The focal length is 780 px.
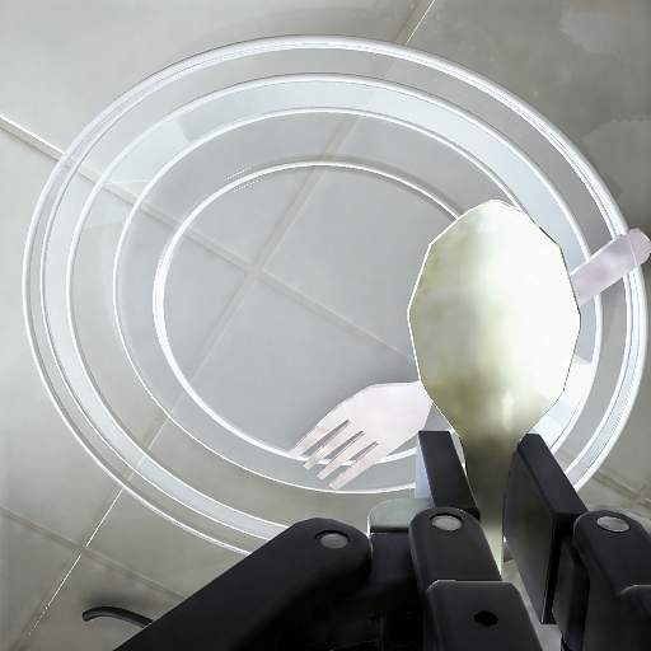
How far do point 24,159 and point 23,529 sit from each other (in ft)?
0.525

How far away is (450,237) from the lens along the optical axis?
140 millimetres

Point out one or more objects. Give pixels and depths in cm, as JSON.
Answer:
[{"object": "plastic fork", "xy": [397, 420], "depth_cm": 25.7}, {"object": "plastic spoon", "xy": [511, 355], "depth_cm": 15.1}]

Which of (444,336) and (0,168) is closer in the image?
(444,336)

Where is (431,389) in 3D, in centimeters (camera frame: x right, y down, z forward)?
(2.1, 1.3, 15.4)

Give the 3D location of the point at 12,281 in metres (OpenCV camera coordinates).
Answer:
(-0.102, -0.014, 0.256)

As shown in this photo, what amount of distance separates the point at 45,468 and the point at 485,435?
0.201m

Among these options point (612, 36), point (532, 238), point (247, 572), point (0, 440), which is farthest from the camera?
point (0, 440)

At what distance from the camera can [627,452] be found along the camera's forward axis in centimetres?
26.2

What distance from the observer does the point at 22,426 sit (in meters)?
0.288

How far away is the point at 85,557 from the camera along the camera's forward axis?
1.055 feet

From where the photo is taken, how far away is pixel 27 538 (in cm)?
32.0

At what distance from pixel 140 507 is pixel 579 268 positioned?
7.42 inches

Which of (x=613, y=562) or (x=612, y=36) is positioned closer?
(x=613, y=562)

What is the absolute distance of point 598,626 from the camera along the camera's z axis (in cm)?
11.3

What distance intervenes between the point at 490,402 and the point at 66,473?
7.79 inches

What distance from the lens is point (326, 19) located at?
203 mm

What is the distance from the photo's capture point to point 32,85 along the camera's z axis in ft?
0.724
